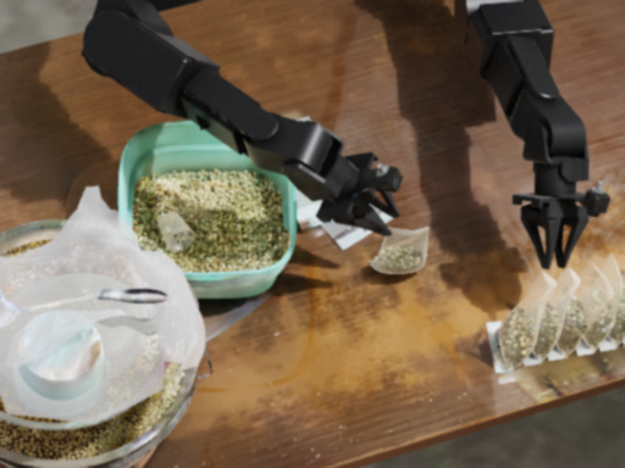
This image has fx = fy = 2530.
Please, the length of the small clear plastic cup?

~6cm.

teleop here, will the small clear plastic cup fit between the pads at 2cm open? Write 1 for yes and 0 for no.

0

